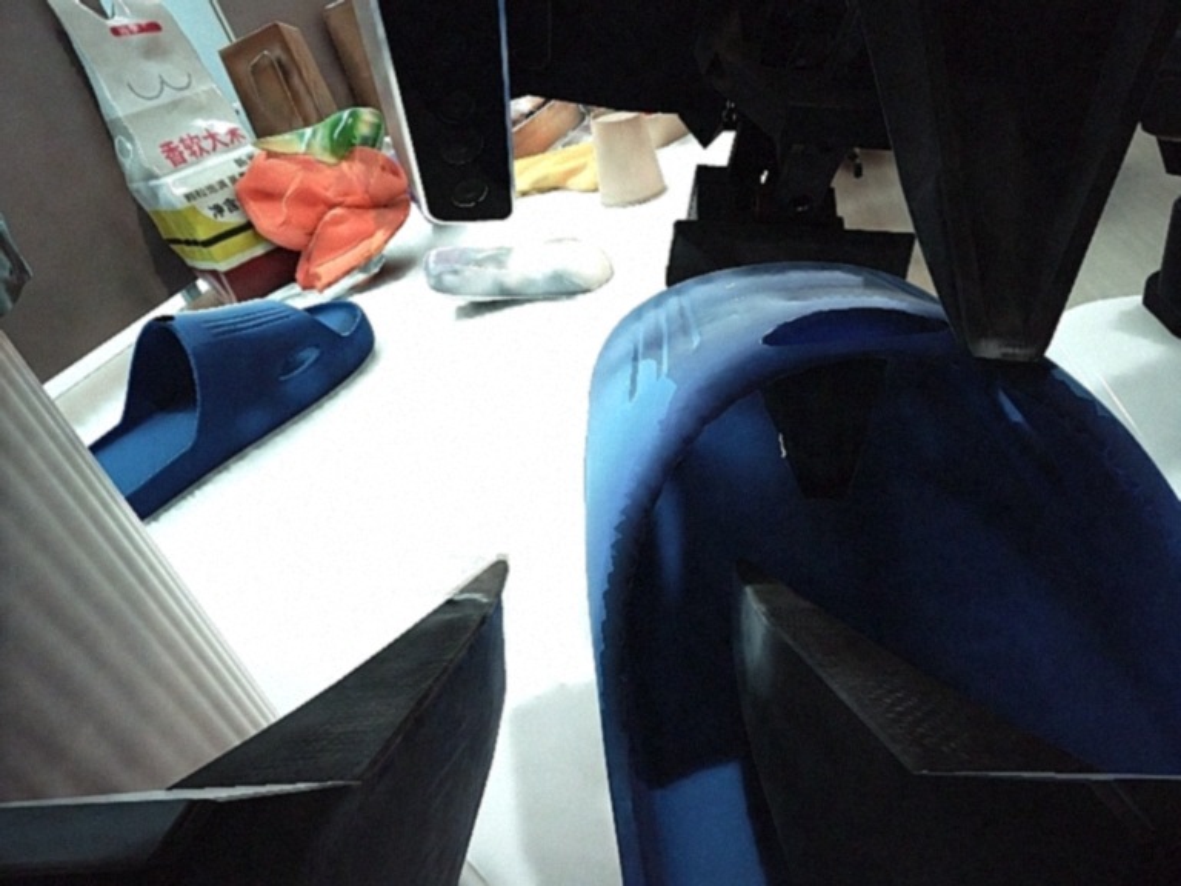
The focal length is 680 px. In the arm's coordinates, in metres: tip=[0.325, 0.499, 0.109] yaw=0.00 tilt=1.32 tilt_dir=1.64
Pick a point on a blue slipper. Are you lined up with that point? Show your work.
Blue slipper: pixel (269, 357)
Spot straight below the gripper: (649, 673)
Offset right in the picture ≈ -0.259 m
Offset up in the picture ≈ 0.344 m
Picture right, in the arm's axes = (cos(yaw), sin(yaw)) = (cos(0.00), sin(0.00)) = (1.000, 0.000)
Picture up, in the arm's axes = (-sin(yaw), cos(yaw)) = (0.000, 1.000)
Move = offset right * picture right + offset up * picture up = -0.259 * (1.000, 0.000) + 0.344 * (0.000, 1.000) = (-0.259, 0.344) m
Target = tip + move = (0.325, 0.499) + (-0.259, 0.344) = (0.066, 0.843) m
Length of the move = sqrt((-0.259)^2 + 0.344^2) = 0.431 m
Lined up (within 0.02 m)? 0.431 >= 0.02, so no
